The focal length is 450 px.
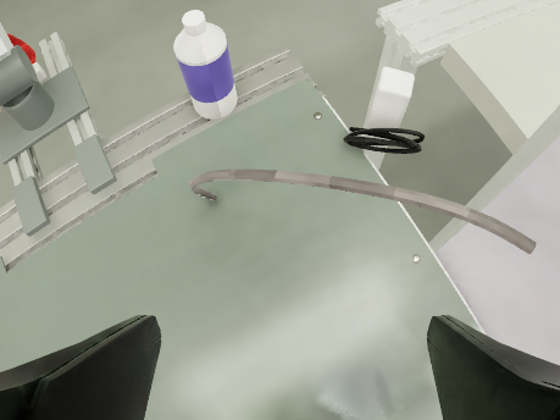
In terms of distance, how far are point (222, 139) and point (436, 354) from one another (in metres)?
0.386

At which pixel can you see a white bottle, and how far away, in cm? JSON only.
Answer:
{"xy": [192, 45], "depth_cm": 38.8}

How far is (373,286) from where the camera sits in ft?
1.387

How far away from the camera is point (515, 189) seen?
267 millimetres

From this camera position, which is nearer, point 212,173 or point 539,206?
point 539,206

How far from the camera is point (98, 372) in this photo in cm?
10.3

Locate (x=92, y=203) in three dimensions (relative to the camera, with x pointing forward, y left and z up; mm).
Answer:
(470, 205, 10)

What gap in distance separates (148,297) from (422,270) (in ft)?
0.889

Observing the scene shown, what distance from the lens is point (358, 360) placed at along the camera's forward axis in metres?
0.400

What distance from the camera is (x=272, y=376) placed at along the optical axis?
1.306 feet

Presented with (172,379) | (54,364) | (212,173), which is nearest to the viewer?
(54,364)

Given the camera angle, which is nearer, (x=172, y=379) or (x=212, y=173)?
(x=212, y=173)

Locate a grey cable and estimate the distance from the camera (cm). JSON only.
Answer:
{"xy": [492, 222], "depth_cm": 19.2}

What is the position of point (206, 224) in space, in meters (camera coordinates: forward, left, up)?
(0.451, 0.073, -0.014)

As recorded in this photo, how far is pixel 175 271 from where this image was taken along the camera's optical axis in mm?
436

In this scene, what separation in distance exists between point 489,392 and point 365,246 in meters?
0.348

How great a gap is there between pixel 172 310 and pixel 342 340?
0.165 m

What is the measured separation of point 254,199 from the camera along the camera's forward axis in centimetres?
45.8

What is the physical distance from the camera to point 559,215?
0.234 m
